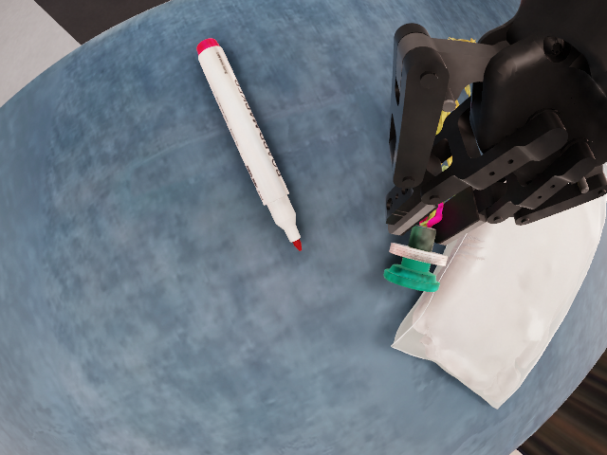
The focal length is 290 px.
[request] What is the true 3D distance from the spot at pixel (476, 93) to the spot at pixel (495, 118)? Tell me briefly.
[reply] My estimate is 15 millimetres.
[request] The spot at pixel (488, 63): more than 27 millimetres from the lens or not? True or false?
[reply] true
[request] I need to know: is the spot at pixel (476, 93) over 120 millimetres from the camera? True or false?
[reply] false
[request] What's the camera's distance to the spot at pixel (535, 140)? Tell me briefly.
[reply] Its depth is about 67 millimetres.
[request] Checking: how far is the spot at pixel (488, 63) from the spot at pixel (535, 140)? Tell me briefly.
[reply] Best guess: 28 millimetres.
